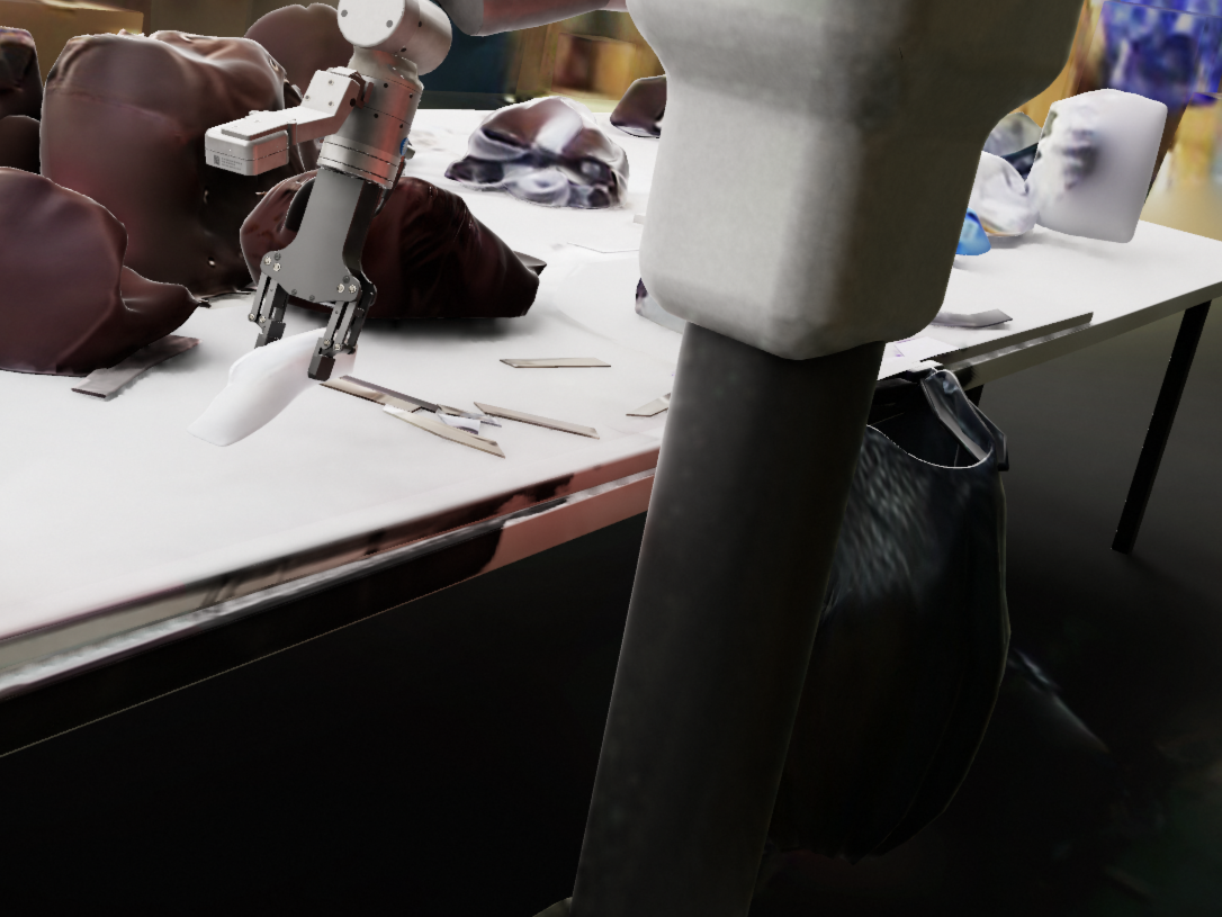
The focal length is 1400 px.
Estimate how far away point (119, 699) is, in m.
0.763
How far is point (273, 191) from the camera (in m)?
1.332
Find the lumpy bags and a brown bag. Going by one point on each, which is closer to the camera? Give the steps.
Lumpy bags: pixel (544, 150), depth ≈ 234.1 cm
Brown bag: pixel (38, 306), depth ≈ 108.7 cm
Comparison: 108.7 < 234.1
Closer to the camera: brown bag
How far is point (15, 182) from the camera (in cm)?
111.5
